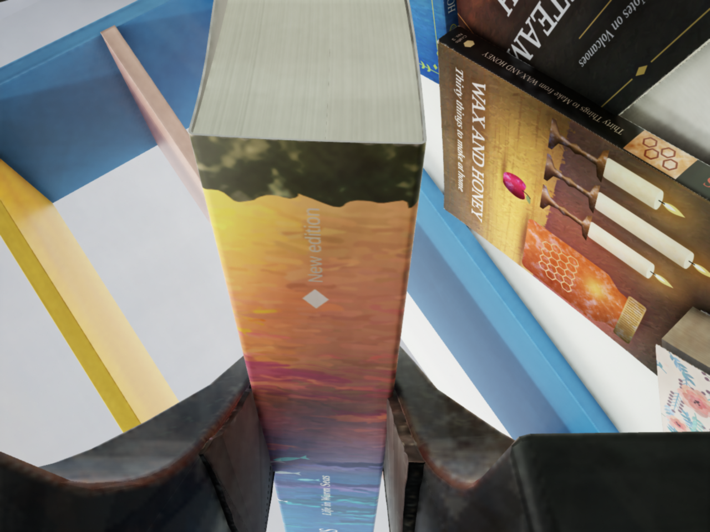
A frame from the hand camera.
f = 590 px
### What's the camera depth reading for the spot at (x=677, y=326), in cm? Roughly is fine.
Estimated at 25 centimetres.

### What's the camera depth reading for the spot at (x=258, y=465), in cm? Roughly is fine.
Estimated at 12 centimetres.

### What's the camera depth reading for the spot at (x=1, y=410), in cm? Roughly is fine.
Estimated at 78 centimetres.

